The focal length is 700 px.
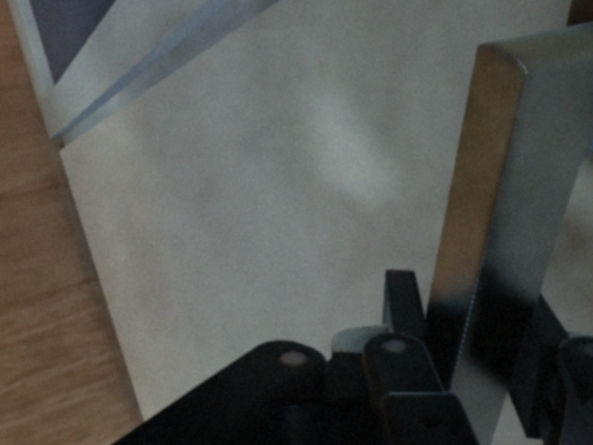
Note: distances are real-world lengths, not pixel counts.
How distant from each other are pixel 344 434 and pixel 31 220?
92.0cm

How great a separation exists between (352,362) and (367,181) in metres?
0.15

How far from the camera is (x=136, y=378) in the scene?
0.94m

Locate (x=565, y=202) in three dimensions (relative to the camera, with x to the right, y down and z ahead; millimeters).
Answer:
(49, -4, 123)

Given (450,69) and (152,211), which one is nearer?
(450,69)

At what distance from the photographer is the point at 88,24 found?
65.5cm

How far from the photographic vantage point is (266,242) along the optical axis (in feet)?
1.26

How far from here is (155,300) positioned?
68.8 centimetres

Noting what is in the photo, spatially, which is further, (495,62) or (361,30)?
(361,30)

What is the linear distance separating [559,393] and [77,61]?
62.9 cm

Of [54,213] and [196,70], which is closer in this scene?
[196,70]

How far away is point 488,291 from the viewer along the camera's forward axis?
12.6cm

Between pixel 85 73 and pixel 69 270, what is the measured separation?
1.329 ft

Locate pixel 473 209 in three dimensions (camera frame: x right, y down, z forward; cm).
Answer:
(3.0, -0.2, 11.7)

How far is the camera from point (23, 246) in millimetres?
960

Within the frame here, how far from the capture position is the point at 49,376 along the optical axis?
3.190ft

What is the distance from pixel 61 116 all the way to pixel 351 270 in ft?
2.06

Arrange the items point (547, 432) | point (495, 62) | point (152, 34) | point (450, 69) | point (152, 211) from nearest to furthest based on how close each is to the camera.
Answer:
point (495, 62) → point (547, 432) → point (450, 69) → point (152, 34) → point (152, 211)

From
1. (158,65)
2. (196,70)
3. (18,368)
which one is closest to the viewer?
(196,70)

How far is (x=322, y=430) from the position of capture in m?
0.12

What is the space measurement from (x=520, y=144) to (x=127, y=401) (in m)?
0.99

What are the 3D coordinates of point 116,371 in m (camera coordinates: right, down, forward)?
(-0.257, 0.214, 1.010)

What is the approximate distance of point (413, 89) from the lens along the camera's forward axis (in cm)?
23.0
